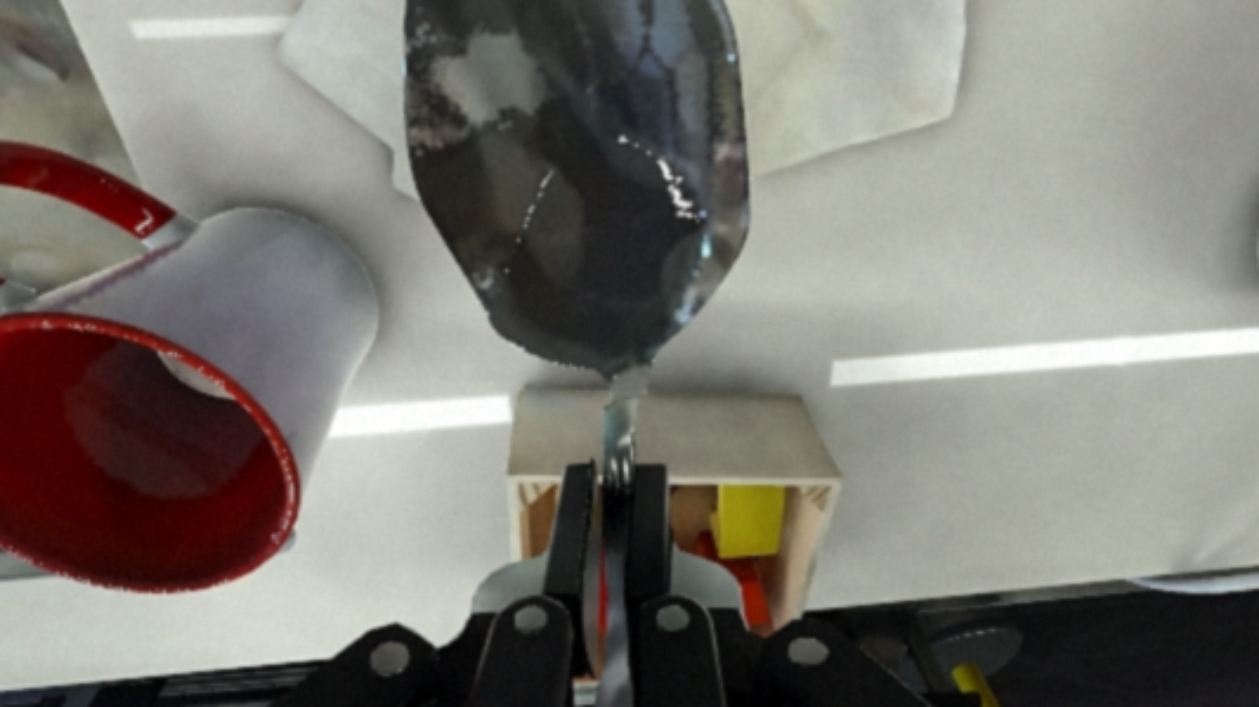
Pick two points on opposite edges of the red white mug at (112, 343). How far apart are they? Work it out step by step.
Physical span ≈ 12.1 cm
Edge pixels: (51, 572), (153, 196)
Span in pixels = √((153 - 51)² + (572 - 196)²) = 390 px
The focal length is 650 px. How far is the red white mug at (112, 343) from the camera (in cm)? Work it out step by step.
Distance = focal length × physical span / span in pixels = 650 × 12.1 / 390 = 20.2 cm
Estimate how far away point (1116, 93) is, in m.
0.249
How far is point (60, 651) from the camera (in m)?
0.353
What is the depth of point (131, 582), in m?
0.186
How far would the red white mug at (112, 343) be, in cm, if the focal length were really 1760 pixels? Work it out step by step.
Distance = focal length × physical span / span in pixels = 1760 × 12.1 / 390 = 54.6 cm
